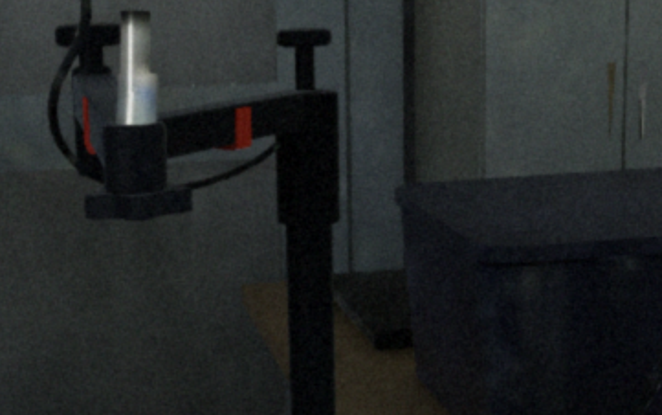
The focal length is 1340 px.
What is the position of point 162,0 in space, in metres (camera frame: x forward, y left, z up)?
(2.257, 0.285, 0.349)

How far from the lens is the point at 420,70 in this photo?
2.34 m

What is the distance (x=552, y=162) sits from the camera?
2068mm

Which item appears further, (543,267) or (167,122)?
(543,267)

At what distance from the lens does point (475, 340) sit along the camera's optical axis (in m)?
1.26

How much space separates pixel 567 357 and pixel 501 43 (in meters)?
0.87

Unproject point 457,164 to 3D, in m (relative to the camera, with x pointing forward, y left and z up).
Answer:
(2.166, -0.202, 0.069)

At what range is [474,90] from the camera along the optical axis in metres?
2.07

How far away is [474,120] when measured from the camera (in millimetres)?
2074

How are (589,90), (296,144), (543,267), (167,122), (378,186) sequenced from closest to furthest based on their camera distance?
(167,122), (296,144), (543,267), (589,90), (378,186)

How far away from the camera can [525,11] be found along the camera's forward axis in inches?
79.37

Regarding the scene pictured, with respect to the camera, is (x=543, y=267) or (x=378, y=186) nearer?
(x=543, y=267)

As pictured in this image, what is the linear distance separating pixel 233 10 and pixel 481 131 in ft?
1.67

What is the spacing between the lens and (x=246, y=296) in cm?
188.7

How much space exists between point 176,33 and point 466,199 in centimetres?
99.3

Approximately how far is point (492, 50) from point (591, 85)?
16.8 centimetres

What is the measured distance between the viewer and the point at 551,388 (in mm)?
1245

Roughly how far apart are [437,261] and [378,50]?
3.325 ft

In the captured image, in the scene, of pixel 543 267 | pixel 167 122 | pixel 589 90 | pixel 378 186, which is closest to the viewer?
pixel 167 122

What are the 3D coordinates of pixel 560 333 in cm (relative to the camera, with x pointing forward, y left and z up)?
(123.2, -20.9, -11.5)

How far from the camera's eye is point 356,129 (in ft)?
7.66

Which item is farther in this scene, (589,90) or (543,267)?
(589,90)

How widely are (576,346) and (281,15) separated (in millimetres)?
1178
